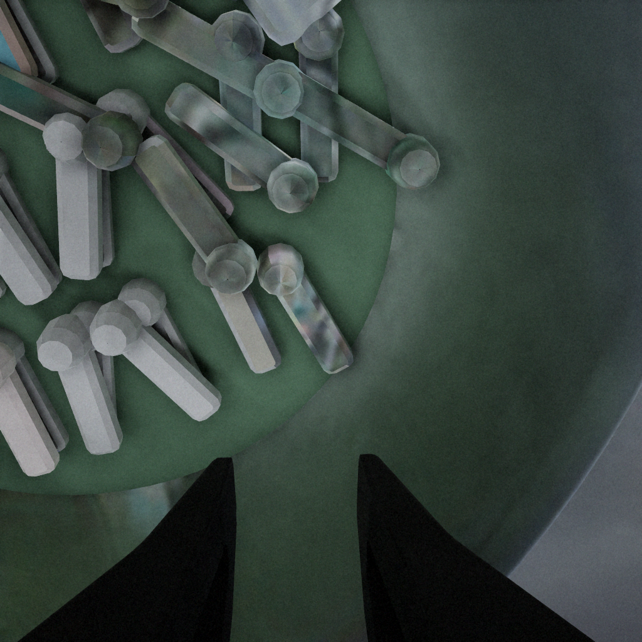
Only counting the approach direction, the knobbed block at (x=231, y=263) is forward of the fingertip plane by 76 millimeters.
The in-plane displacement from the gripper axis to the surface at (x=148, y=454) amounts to 54 millimeters to the left and 73 millimeters down.
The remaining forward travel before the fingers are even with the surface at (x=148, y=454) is 99 millimeters.
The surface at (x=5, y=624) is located 146 millimeters from the end effector's fingertips.
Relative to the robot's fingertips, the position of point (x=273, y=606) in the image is lower.
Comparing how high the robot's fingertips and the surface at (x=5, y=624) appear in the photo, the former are higher.
